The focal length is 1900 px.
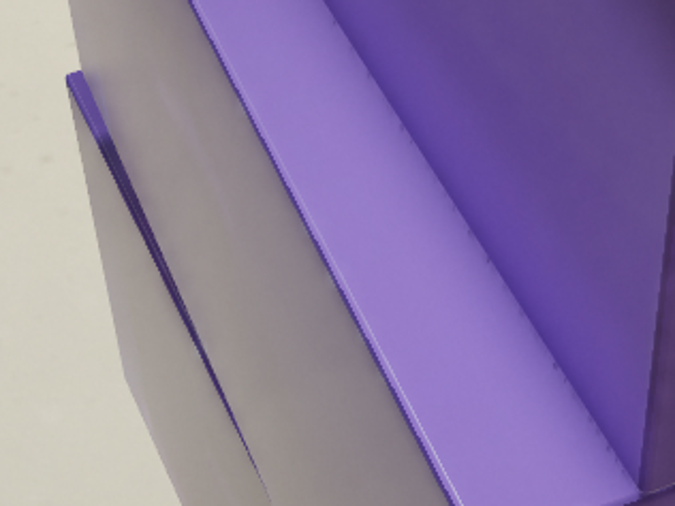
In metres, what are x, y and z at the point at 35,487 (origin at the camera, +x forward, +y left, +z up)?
(0.443, 0.069, -0.054)

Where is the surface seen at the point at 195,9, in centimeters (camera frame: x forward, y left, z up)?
(19.7, 1.5, 2.5)

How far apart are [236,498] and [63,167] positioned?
255 millimetres

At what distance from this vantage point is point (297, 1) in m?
0.197

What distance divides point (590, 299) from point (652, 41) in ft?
0.101

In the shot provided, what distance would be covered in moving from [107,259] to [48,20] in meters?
0.246

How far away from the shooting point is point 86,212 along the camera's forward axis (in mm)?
505

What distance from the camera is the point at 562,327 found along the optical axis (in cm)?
15.6

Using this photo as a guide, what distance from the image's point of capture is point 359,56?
189mm

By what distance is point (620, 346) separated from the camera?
14.5 centimetres

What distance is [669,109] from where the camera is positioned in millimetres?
123

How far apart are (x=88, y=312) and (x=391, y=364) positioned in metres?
0.325

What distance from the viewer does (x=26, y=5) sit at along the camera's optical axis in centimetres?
56.7

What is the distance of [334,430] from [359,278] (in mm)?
26

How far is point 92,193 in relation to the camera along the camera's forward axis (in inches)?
12.62

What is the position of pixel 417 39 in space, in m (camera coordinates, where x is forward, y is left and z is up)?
(0.170, -0.007, 0.019)

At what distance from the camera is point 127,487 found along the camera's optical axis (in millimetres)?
441
